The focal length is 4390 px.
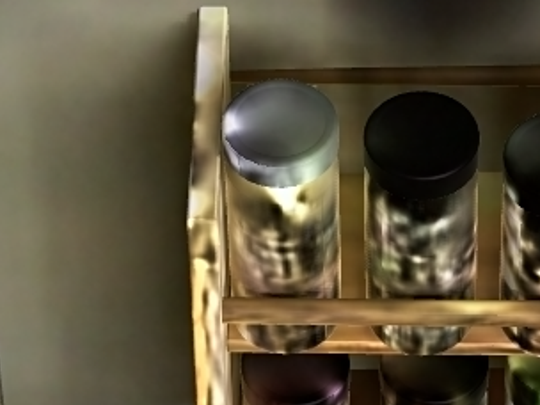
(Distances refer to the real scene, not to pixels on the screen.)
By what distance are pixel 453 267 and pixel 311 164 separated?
3.12 inches

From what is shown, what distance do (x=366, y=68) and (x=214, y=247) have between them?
0.120m

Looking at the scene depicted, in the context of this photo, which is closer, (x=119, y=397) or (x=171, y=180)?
(x=171, y=180)

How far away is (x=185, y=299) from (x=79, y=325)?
4.8 cm

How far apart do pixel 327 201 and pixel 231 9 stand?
90 millimetres

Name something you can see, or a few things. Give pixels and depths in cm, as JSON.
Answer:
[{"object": "spice jar", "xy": [441, 230], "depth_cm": 161.3}]

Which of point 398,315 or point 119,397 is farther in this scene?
point 119,397

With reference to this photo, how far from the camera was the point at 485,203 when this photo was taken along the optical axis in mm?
1721

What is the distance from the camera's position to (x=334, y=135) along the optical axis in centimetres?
159.5

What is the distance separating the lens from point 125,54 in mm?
1676

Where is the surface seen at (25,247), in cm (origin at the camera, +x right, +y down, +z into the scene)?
(-9.8, 1.8, 176.9)

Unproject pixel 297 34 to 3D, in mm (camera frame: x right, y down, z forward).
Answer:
(10, -64, 1667)

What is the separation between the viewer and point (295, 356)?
1.713 m

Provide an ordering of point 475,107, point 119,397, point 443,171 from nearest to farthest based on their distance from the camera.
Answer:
point 443,171 < point 475,107 < point 119,397

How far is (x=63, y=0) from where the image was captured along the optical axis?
165.2cm

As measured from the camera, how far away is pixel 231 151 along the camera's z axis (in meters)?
1.594

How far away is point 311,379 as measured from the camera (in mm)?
1706

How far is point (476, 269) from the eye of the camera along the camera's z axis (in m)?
1.701
